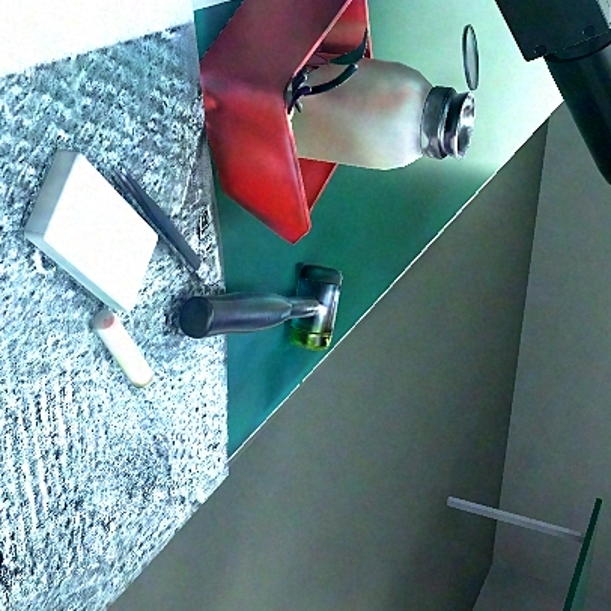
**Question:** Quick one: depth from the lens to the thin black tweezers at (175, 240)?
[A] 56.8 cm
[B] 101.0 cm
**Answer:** [A]

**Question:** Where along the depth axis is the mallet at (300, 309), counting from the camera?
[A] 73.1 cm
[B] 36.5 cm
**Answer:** [A]

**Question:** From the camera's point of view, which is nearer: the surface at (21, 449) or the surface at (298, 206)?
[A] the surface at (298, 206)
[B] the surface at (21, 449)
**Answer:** [B]

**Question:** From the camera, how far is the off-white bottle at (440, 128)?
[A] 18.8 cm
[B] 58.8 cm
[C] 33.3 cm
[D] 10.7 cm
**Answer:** [B]

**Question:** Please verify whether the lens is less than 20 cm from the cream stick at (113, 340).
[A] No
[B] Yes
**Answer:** [A]

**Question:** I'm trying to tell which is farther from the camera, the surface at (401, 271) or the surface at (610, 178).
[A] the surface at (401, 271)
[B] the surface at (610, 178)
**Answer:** [A]

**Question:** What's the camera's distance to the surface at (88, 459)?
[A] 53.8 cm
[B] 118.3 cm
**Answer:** [A]

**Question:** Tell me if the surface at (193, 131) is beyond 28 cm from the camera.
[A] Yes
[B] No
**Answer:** [A]

